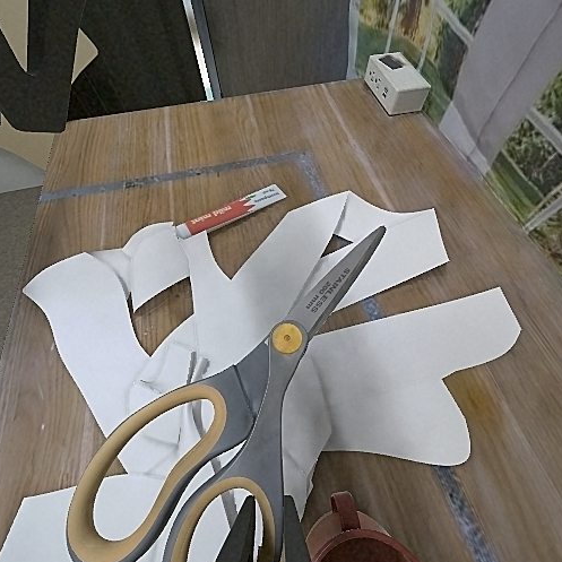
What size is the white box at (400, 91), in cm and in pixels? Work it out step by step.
Real size ≈ 15.3 cm
Opposite edges: (369, 57), (418, 110)
Apparent size = √((418 - 369)² + (110 - 57)²) = 72 px
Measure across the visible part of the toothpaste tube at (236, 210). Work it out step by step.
Real size ≈ 18.2 cm
Opposite edges: (177, 236), (281, 191)
Apparent size = √((281 - 177)² + (236 - 191)²) = 113 px
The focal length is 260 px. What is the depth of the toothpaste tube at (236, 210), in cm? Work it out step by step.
Depth = focal length · real size / apparent size = 260 · 18.2 / 113 = 41.9 cm
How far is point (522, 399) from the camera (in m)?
0.288
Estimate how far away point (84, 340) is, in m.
0.318
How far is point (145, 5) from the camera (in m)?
1.201
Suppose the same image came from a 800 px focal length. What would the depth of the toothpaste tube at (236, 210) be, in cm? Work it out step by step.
Depth = focal length · real size / apparent size = 800 · 18.2 / 113 = 128.8 cm
